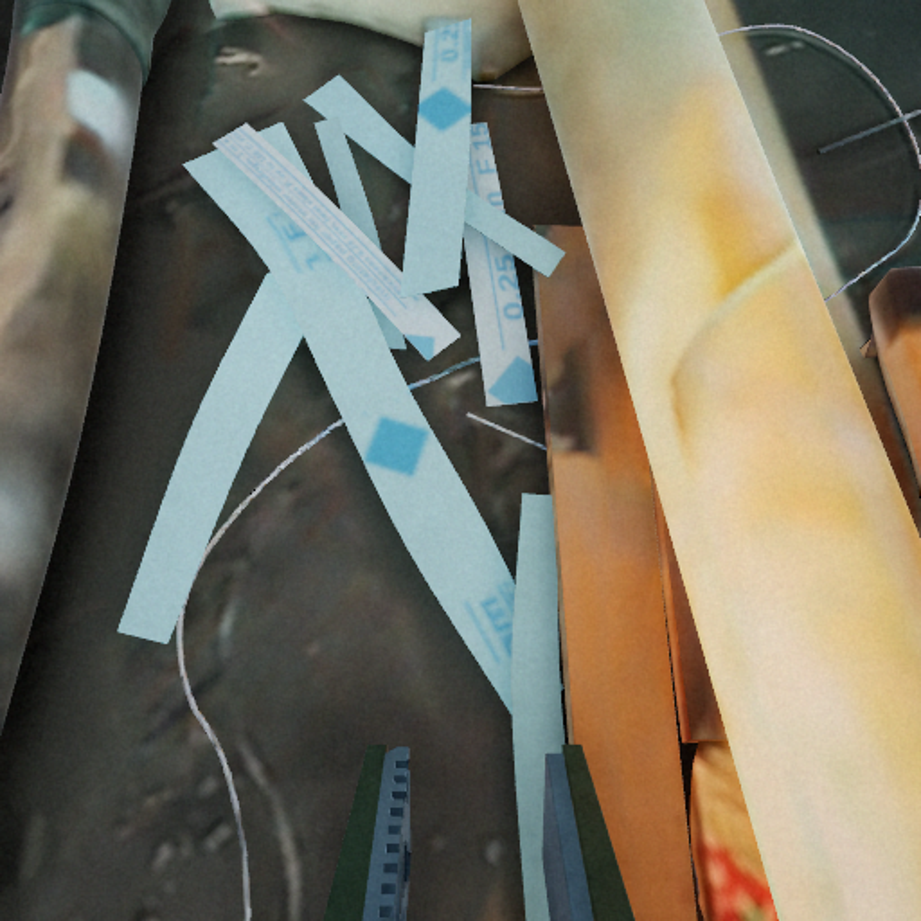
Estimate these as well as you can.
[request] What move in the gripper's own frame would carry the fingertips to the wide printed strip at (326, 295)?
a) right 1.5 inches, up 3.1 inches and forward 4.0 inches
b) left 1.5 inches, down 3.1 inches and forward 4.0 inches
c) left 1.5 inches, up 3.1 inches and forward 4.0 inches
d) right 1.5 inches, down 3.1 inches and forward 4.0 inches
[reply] c) left 1.5 inches, up 3.1 inches and forward 4.0 inches
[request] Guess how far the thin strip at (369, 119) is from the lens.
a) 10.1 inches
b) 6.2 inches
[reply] a) 10.1 inches
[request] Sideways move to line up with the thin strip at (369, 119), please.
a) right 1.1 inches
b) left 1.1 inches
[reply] b) left 1.1 inches
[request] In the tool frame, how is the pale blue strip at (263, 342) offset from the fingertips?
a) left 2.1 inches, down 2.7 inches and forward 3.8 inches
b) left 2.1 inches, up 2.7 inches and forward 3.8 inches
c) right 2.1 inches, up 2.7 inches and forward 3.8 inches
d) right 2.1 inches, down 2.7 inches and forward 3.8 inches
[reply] b) left 2.1 inches, up 2.7 inches and forward 3.8 inches
